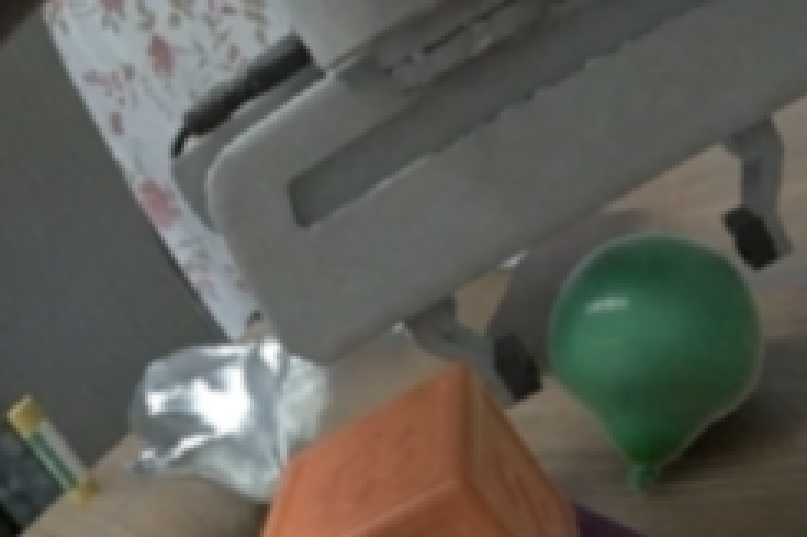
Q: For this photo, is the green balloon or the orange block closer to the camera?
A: The orange block.
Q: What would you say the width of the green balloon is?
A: 2.6 inches.
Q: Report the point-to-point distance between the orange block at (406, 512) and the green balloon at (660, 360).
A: 4.4 inches.
